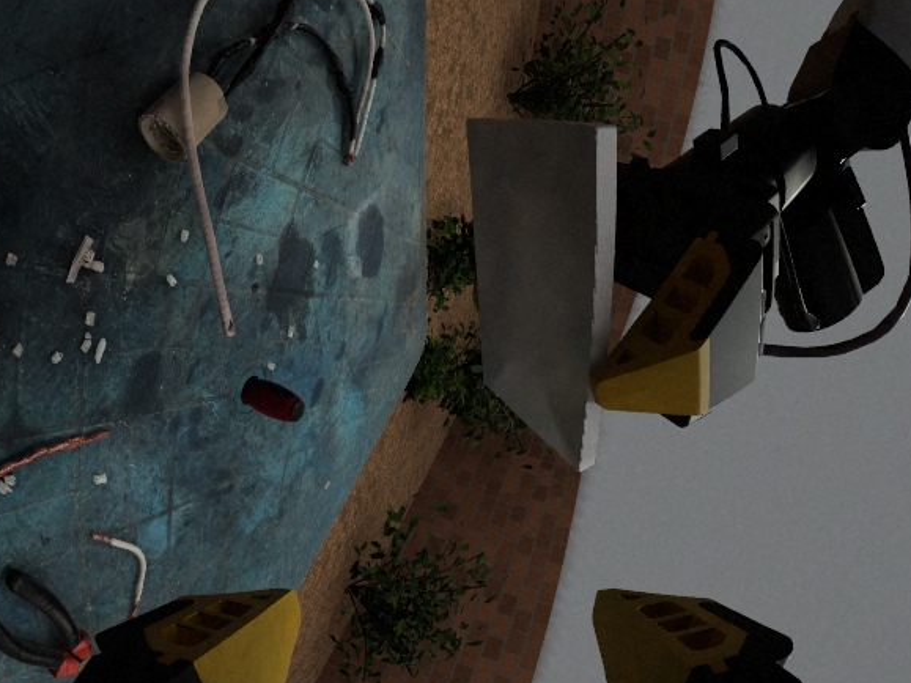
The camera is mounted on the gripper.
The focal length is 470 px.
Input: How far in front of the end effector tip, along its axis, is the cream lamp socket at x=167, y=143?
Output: About 4.2in
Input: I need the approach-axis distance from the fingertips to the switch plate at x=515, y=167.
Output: About 1.5in
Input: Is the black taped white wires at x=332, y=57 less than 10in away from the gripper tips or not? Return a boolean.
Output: False
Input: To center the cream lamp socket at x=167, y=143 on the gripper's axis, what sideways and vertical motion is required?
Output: Left by 6.1in, up by 6.9in
